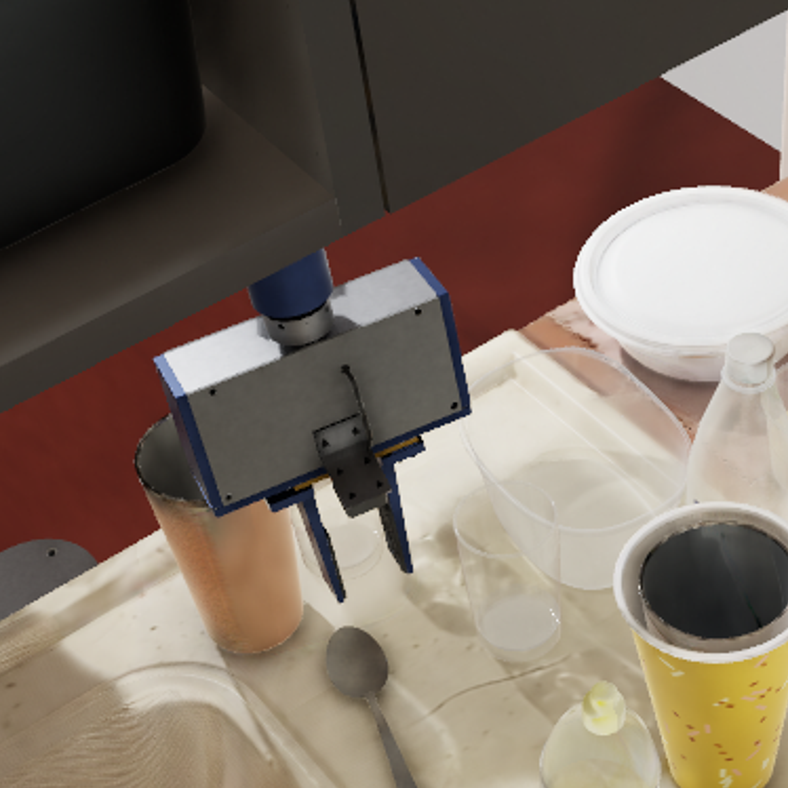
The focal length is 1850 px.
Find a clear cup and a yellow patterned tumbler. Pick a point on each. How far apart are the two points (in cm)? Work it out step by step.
Clear cup: pixel (515, 597), depth: about 118.2 cm
Yellow patterned tumbler: pixel (727, 721), depth: about 106.3 cm
Gap in the image plane: about 13.8 cm
Depth gap = 118.2 - 106.3 = 11.9 cm
Straight-line distance = sqrt(gap in the image plane^2 + depth gap^2) = sqrt(13.8^2 + 11.9^2) = 18.2 cm
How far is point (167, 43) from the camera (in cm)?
46.5
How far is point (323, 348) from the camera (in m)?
0.961
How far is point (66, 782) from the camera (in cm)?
124.4
